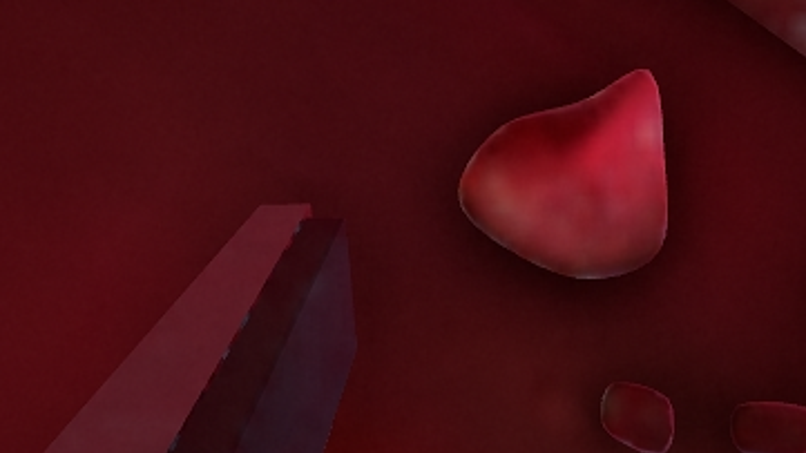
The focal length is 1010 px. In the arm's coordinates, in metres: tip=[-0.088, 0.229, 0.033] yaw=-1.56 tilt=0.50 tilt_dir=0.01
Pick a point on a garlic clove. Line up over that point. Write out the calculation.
Garlic clove: at (548, 179)
Where the gripper would land: (574, 296)
Error right in the picture ≈ -0.003 m
Error up in the picture ≈ 0.011 m
Picture right, in the arm's axes = (cos(yaw), sin(yaw)) = (cos(-1.56), sin(-1.56)) = (0.011, -1.000)
Picture up, in the arm's axes = (-sin(yaw), cos(yaw)) = (1.000, 0.011)
Move = error right × picture right + error up × picture up = -0.003 × (0.011, -1.000) + 0.011 × (1.000, 0.011) = (0.011, 0.003) m
Goal = tip + move = (-0.088, 0.229) + (0.011, 0.003) = (-0.077, 0.232) m
Distance to move = √(0.011² + 0.003²) = 0.011 m
Already lined up (within 0.02 m)? 0.011 < 0.02, so yes
